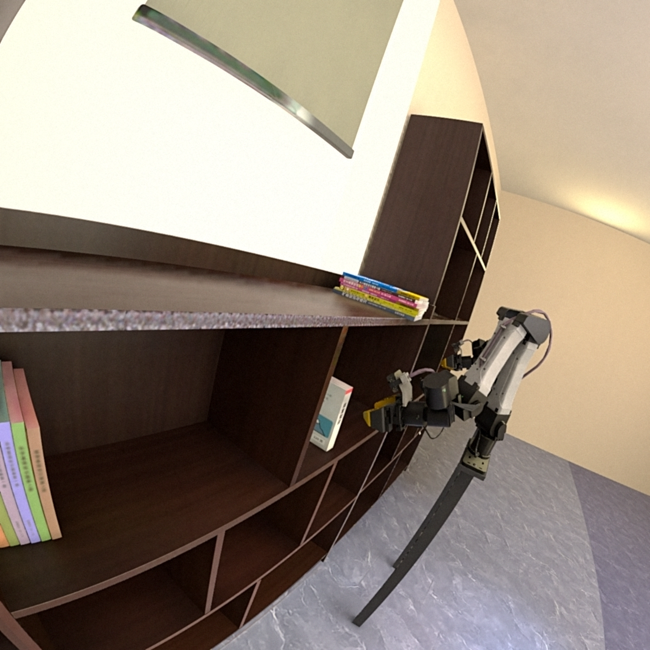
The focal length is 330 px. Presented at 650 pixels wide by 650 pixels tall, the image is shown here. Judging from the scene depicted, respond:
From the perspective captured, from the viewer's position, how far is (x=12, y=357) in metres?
0.34

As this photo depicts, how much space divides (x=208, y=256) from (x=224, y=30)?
0.52 meters

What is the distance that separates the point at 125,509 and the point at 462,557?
1886mm

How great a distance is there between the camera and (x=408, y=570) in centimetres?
86.0

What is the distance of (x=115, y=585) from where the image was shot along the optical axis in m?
0.50

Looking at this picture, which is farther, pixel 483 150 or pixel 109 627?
pixel 483 150

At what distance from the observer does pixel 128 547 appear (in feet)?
1.13

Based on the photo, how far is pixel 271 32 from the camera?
570 millimetres

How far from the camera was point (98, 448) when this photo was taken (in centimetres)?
51.3

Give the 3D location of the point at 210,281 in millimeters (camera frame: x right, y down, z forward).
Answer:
(-182, -70, 497)

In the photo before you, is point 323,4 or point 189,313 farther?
point 323,4

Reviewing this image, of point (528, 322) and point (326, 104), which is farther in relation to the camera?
point (326, 104)

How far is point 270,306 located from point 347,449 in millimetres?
563

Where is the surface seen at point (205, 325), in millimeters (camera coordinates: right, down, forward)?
(-121, 0, 317)

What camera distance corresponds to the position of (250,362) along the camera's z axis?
683 millimetres

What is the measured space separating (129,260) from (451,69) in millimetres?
1797

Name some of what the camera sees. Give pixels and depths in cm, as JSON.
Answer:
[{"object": "lavender book", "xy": [6, 450], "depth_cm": 22.5}]

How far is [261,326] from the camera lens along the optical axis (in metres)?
0.39
